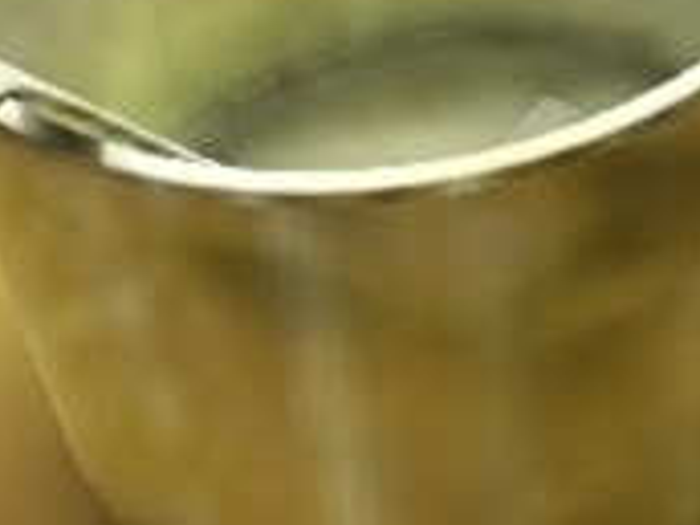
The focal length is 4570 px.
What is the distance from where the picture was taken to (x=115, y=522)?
638mm

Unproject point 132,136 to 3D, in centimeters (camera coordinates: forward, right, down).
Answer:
(55.1, -2.6, -1.5)

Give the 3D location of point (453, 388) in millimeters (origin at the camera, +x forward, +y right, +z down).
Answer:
(570, 13, 16)

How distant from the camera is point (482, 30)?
0.690 meters

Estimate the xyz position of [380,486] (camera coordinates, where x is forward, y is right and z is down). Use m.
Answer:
(0.586, 0.004, 0.029)

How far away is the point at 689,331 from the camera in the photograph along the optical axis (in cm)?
57.7

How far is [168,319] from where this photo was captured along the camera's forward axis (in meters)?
0.570

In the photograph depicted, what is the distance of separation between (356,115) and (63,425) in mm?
78

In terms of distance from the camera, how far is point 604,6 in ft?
2.234

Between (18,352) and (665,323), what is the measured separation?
126 millimetres

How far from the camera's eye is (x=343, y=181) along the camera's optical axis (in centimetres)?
53.7

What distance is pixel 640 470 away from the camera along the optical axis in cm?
59.3

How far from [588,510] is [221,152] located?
0.111 m

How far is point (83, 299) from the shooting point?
580 mm

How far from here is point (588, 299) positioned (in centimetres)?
56.2
